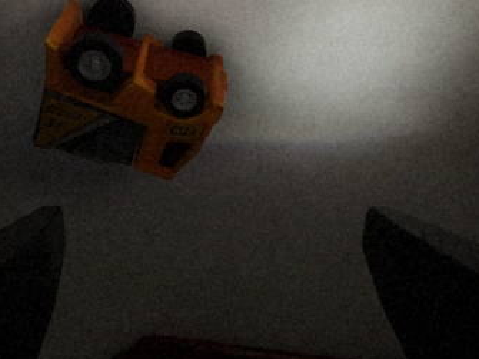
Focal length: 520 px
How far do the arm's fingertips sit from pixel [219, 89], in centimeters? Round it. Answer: The gap is 3 centimetres.
